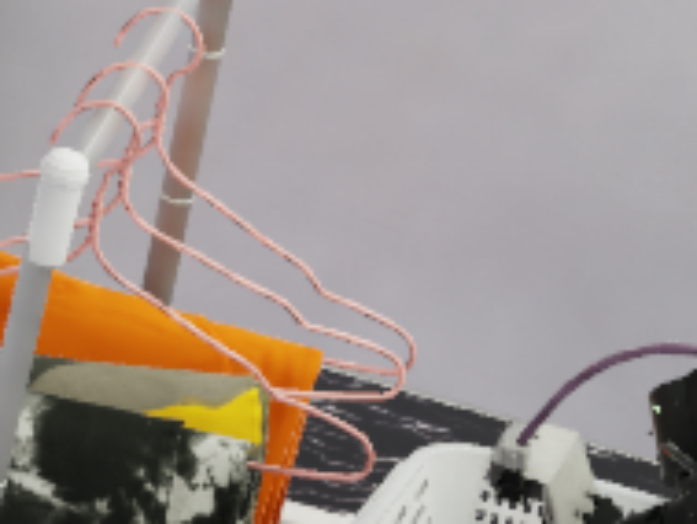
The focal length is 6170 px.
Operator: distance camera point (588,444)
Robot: Close to 4.70 m.
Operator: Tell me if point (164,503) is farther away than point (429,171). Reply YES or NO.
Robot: NO.
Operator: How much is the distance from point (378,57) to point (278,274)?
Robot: They're about 0.20 m apart.
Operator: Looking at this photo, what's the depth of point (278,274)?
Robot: It's about 4.73 m away.
